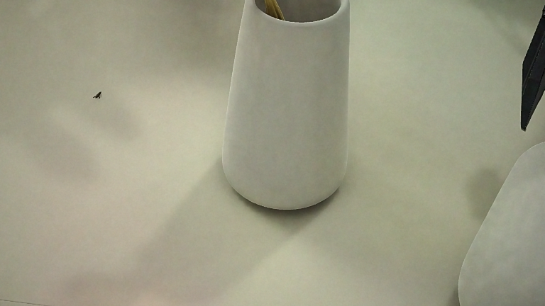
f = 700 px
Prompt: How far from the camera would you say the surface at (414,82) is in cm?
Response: around 54.5 cm

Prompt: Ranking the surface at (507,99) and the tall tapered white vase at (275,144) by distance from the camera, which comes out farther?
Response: the surface at (507,99)

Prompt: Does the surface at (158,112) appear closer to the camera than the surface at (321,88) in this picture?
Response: no

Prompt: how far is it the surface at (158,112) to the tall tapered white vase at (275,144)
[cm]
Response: around 13.4 cm

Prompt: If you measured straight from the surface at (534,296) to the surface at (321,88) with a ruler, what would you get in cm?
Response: around 15.2 cm

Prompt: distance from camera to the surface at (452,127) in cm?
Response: around 51.0 cm

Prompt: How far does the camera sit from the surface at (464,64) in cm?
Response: around 56.5 cm

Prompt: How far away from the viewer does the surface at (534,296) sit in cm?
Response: around 33.1 cm

